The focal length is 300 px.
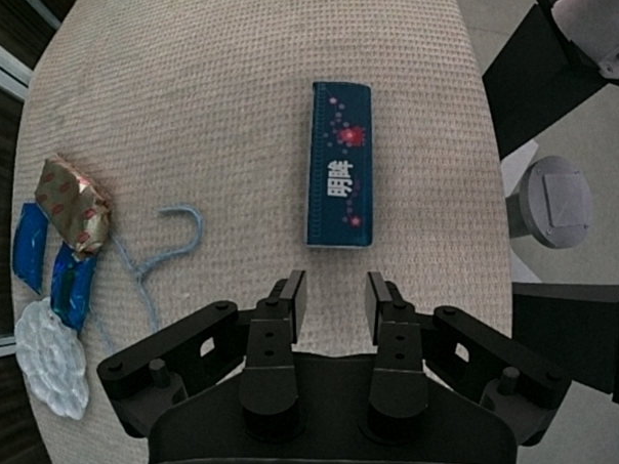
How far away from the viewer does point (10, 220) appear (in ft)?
1.465

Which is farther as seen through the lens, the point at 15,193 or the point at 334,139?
the point at 15,193

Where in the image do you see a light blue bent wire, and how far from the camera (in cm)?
(164, 209), 29.7 cm

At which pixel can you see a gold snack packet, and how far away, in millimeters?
(58, 195), 279 millimeters

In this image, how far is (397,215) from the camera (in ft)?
0.924

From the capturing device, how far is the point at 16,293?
0.313m

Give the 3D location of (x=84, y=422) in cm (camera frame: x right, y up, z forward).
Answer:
(-32.1, -26.4, 28.3)

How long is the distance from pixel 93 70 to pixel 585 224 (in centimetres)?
97.5

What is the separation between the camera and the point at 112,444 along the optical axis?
27.6cm

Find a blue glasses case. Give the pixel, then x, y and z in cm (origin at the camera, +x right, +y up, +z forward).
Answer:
(343, 166), at (2.9, 5.6, 25.3)

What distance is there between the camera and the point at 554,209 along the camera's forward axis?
0.460 metres

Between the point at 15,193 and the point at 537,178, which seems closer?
the point at 15,193

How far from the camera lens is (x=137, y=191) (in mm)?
309

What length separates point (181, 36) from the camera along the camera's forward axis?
13.15 inches

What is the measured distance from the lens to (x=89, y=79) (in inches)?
13.52

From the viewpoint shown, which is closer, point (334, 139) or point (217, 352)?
point (217, 352)

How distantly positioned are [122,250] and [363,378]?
319 millimetres

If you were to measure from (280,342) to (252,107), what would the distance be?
28.9cm

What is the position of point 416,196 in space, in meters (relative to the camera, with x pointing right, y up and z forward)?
(0.105, 0.035, 0.282)

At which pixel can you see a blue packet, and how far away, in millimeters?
(74, 289), 278 millimeters

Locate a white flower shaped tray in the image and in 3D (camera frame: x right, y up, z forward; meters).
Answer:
[52, 356], at (-0.364, -0.175, 0.292)

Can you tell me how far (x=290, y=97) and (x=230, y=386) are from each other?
301 mm
